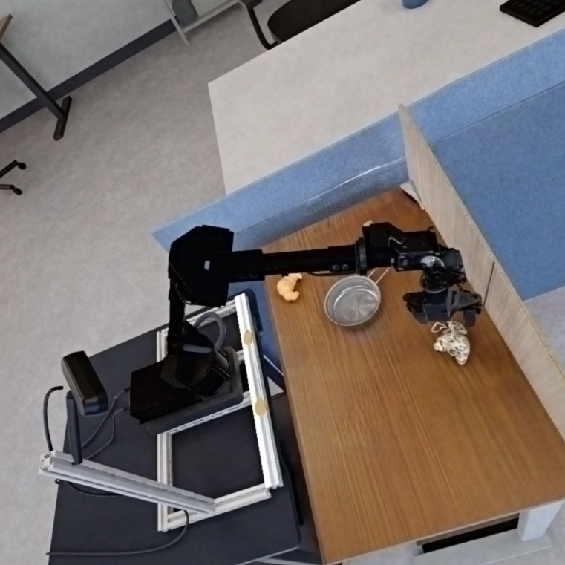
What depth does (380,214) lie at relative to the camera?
0.872 m

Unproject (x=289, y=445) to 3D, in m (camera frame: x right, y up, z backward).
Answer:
(0.019, -0.472, -1.269)

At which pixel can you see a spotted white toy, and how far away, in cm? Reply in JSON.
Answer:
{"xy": [454, 335], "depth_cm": 64.3}

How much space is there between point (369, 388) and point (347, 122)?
65.4 cm

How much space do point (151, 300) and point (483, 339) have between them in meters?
1.702

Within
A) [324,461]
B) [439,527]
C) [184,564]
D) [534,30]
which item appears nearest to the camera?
[439,527]

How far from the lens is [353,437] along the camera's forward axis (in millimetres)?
657

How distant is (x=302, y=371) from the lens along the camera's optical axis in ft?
2.466

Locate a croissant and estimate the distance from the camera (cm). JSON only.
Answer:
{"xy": [288, 283], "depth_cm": 83.8}

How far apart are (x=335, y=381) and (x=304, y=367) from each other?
64mm

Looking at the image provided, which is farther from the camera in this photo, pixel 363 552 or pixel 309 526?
pixel 309 526

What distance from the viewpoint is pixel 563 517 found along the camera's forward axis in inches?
41.84

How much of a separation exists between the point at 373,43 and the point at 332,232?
2.070 feet

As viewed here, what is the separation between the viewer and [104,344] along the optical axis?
2049mm

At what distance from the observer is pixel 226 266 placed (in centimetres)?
53.0

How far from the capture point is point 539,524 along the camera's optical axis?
81.4 centimetres

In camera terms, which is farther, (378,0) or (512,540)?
(378,0)

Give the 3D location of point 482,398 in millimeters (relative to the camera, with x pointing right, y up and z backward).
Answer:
(283, -163, -616)

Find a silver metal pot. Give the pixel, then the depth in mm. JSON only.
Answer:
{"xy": [341, 307], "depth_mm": 788}

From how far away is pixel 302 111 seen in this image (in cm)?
114.1
